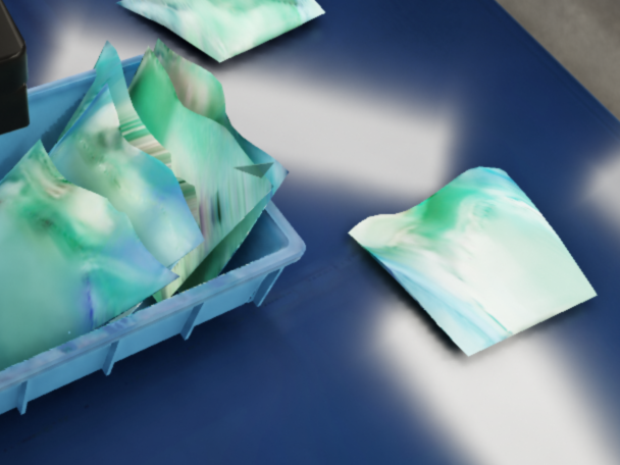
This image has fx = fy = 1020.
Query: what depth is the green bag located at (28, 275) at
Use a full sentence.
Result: Measured from the camera, the green bag located at (28, 275) is 303 mm away.
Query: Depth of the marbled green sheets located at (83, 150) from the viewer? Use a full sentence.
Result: The distance between the lens and the marbled green sheets located at (83, 150) is 317 mm.
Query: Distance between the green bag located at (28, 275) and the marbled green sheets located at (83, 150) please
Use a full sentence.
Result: The estimated distance from the marbled green sheets located at (83, 150) to the green bag located at (28, 275) is 43 mm.
